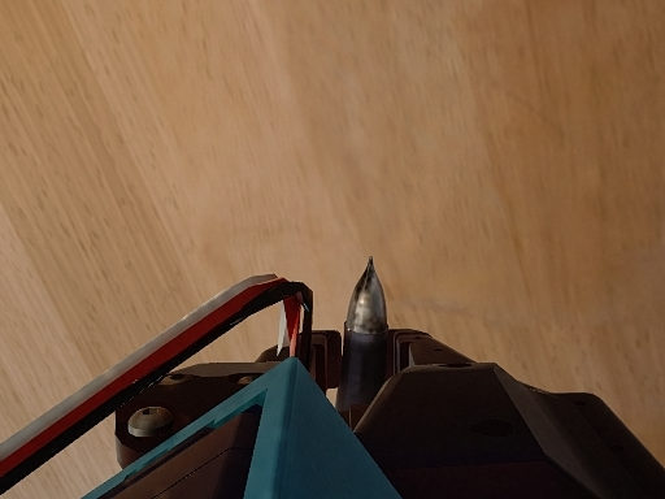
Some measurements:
Q: How far into the scene is the spot at pixel (x=29, y=378), counting from the camera, in centimetres?
A: 31.0 cm
Q: Distance from camera to the spot at pixel (x=629, y=261): does it exceed 50 cm?
A: no
Q: Ranking the spot at pixel (x=395, y=480) and the spot at pixel (x=429, y=269) by distance from the camera, which comes out farther?
A: the spot at pixel (x=429, y=269)
Q: Who is nearer to the camera, the spot at pixel (x=170, y=282) or the spot at pixel (x=518, y=57)?
A: the spot at pixel (x=518, y=57)
